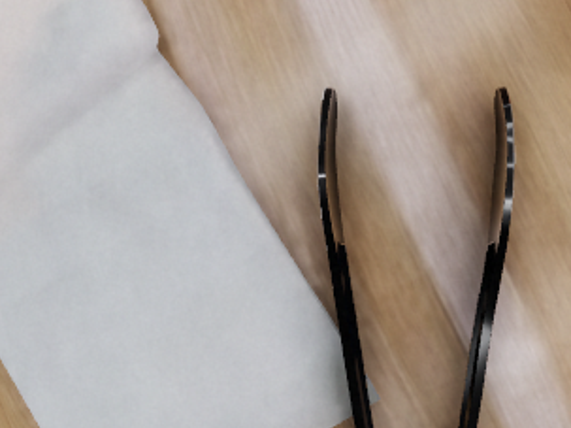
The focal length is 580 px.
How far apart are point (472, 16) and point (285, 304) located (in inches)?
5.01

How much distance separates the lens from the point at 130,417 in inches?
8.90

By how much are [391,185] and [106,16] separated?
5.36 inches

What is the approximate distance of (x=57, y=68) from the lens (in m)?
0.231

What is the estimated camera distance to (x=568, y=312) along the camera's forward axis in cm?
19.1

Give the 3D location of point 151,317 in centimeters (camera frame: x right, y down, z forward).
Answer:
(-5.4, 4.0, 22.3)

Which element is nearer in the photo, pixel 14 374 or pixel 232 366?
pixel 232 366

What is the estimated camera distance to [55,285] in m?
0.232

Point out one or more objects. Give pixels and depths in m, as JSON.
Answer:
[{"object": "white paper napkin", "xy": [127, 176], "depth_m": 0.224}]

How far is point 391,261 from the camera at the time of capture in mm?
205

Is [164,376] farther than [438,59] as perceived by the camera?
Yes

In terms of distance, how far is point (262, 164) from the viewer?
0.215 meters

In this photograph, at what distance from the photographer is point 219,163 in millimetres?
214

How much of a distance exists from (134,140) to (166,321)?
0.071 meters

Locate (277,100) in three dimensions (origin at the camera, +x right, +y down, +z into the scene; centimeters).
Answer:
(-0.3, -4.2, 21.3)

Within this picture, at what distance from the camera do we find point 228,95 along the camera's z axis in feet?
0.712

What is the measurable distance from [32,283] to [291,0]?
0.159 meters
